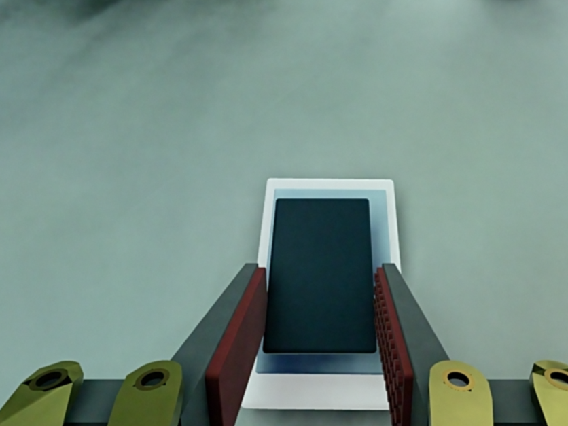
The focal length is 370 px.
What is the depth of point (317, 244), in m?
0.146
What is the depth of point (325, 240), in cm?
14.7
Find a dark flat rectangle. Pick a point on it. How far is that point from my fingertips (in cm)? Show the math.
Where the fingertips would meet: pixel (320, 294), depth ≈ 13.5 cm
Dark flat rectangle: pixel (331, 237), depth ≈ 14.8 cm
Ahead = object depth − fingertip depth = 14.8 − 13.5 = 1.3 cm
Right of the fingertips ≈ 0.4 cm
Down from the fingertips ≈ -2.0 cm
Distance = √(ahead² + right² + down²) = √(1.3² + 0.4² + (-2.0)²) = 2.4 cm
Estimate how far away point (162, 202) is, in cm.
21.1
